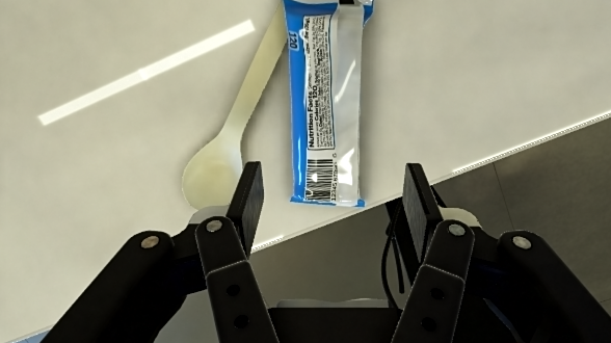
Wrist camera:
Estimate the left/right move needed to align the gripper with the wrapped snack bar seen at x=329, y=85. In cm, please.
left: 0.2 cm
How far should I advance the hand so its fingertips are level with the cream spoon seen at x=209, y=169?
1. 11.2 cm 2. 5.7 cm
2. 5.7 cm
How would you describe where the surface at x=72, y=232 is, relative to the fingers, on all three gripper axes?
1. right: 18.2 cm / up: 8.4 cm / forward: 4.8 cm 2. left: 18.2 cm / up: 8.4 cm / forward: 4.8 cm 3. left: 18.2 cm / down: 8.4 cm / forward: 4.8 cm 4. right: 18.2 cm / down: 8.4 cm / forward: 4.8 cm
3. left: 18.2 cm / down: 8.4 cm / forward: 4.8 cm
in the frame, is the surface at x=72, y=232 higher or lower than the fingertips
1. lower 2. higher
1. lower
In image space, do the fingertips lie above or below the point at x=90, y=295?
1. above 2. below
1. above
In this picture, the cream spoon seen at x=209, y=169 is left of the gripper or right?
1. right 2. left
2. left
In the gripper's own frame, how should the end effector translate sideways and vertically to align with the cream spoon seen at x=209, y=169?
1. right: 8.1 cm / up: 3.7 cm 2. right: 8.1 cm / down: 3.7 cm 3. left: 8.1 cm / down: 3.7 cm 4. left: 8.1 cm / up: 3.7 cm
3. left: 8.1 cm / down: 3.7 cm
